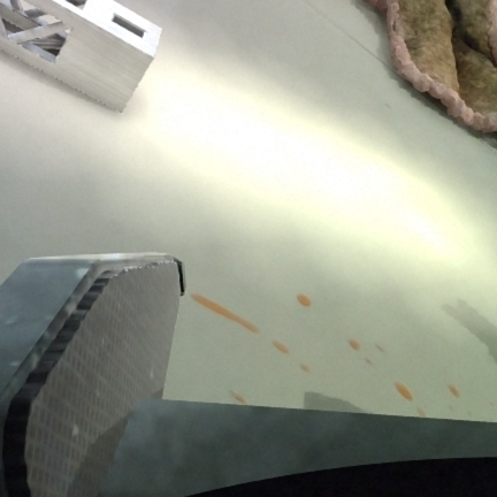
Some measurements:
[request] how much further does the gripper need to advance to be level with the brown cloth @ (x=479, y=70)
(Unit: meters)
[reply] Roughly 0.396 meters.
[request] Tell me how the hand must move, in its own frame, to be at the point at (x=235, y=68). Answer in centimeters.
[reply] The TCP reaches the point at (x=235, y=68) after a tool-frame translation of 5.5 centimeters left, 1.6 centimeters down and 24.3 centimeters forward.
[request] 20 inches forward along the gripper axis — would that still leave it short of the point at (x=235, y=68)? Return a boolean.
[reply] false
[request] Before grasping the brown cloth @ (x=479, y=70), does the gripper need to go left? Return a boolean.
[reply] false
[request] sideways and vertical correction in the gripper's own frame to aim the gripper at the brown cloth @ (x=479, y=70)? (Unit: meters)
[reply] It's 0.068 meters right and 0.044 meters down in the gripper's frame.
